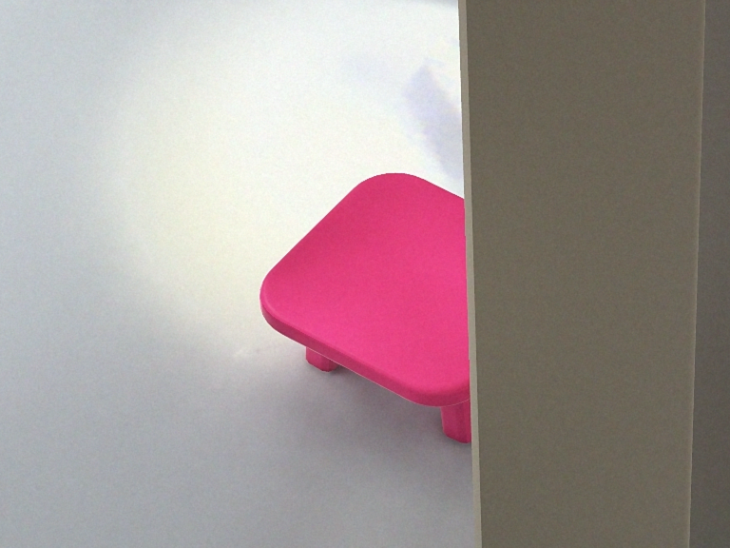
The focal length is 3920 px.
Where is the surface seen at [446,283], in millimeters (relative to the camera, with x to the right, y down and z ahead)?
(93, 11, 4485)

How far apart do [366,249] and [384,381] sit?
0.196m

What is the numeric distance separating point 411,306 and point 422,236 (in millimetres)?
113

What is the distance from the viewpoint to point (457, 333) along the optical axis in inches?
174.43

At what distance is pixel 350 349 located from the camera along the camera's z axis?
4420 millimetres

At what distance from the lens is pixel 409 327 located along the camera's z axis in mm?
4440

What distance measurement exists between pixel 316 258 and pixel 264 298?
0.276 feet

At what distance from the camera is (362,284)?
14.728 feet

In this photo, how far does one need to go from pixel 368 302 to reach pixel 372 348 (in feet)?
0.239

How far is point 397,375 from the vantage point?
14.403ft

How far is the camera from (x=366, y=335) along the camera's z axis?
443.4 cm

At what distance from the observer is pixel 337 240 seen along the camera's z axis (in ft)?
14.897

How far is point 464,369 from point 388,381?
0.086 m

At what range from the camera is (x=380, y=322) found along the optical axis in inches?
175.06

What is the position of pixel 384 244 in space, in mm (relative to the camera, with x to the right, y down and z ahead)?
(23, -34, 4532)

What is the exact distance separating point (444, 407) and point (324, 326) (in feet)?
0.563

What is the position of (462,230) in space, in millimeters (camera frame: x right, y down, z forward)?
(113, -50, 4543)

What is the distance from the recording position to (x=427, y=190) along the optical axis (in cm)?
459.1
